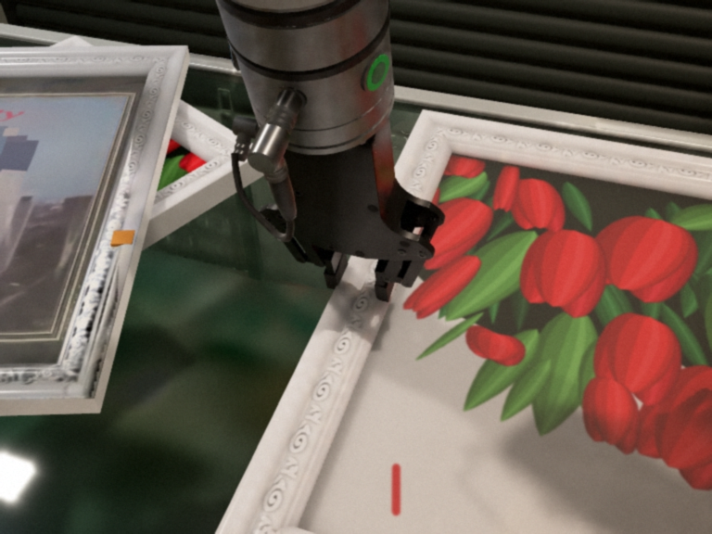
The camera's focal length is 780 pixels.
| camera depth of the point at (612, 43) (cm) | 211 |
| the point at (438, 15) depth (from camera) (cm) | 222 |
| the point at (257, 460) farther than the point at (226, 18) by (cm) | 11 |
| viewer distance to the point at (619, 56) (cm) | 214 |
| distance camera to the point at (1, 298) (cm) | 46 |
| the point at (647, 187) z distance from camera (cm) | 51 |
| direct distance the point at (438, 15)–the point at (619, 56) (cm) | 51 |
